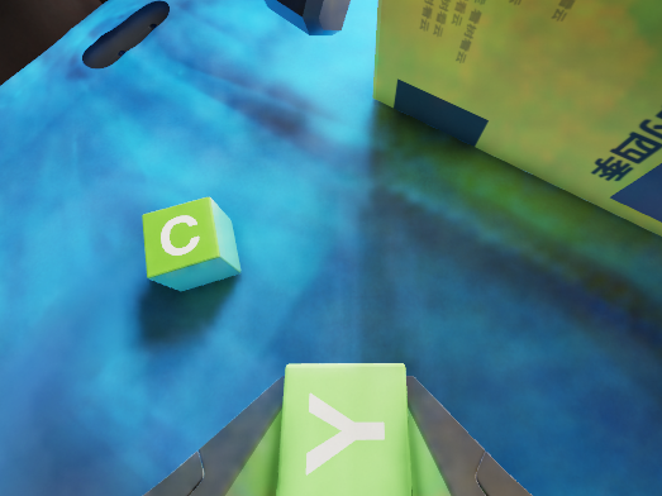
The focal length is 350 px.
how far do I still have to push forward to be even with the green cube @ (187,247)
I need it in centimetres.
5.0 centimetres or so.
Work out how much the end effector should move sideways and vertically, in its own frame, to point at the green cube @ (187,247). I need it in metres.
You'd move 0.067 metres to the left and 0.030 metres up.
